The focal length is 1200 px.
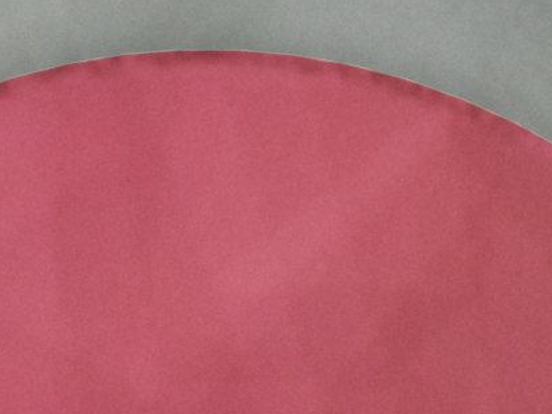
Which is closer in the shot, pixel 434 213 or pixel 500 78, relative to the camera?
pixel 434 213

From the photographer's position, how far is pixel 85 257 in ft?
0.289

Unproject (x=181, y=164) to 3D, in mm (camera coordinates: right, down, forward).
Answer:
(-7, -3, 92)

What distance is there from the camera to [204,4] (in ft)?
0.466

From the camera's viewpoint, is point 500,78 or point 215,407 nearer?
point 215,407

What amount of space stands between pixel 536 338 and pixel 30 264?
0.037 meters

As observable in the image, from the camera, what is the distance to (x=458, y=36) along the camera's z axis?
143 millimetres

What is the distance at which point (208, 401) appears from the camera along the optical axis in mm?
84

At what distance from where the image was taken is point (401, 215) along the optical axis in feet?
0.299

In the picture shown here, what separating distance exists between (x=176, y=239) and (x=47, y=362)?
0.013 meters

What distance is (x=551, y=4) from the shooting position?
5.73 inches

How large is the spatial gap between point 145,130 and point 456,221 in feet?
0.081

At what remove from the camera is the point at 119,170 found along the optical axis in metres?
0.091

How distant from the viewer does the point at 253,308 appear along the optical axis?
0.087 metres

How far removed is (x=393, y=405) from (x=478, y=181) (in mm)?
19

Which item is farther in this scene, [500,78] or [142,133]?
[500,78]

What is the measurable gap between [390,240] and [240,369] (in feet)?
0.049

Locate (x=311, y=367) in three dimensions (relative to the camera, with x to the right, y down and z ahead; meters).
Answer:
(0.003, 0.011, 0.086)

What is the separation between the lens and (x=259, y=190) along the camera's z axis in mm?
91

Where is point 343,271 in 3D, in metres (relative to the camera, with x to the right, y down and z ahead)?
(0.005, 0.005, 0.089)
